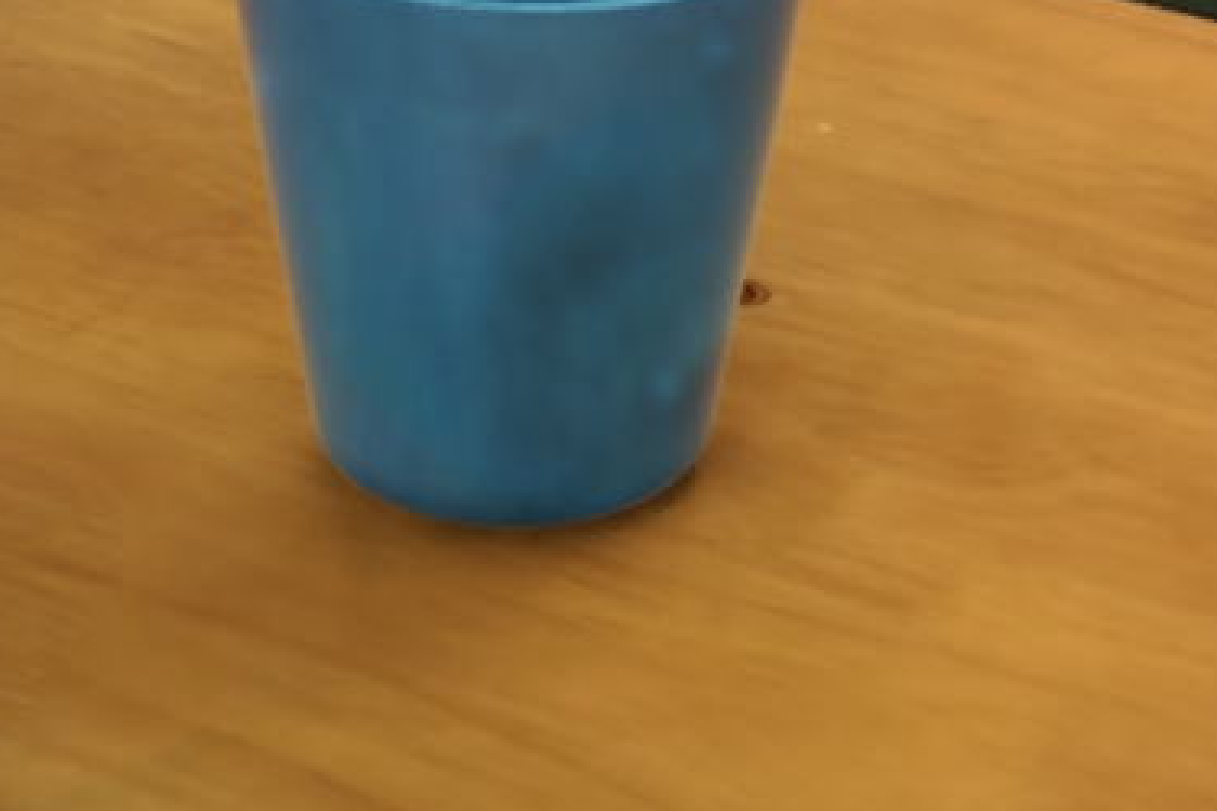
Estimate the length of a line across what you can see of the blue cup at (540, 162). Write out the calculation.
Physical span ≈ 6.6 cm
Edges: (263, 162), (769, 162)
Apparent span = 769 - 263 = 506 px
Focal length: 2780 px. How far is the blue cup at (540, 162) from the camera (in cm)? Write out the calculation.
Depth = focal length × physical span / apparent span = 2780 × 6.6 / 506 = 36.3 cm
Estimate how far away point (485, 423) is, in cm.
36.7
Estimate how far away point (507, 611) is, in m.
0.364
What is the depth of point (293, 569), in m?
0.368
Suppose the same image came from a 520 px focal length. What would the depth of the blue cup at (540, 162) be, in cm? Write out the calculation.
Depth = focal length × physical span / apparent span = 520 × 6.6 / 506 = 6.8 cm
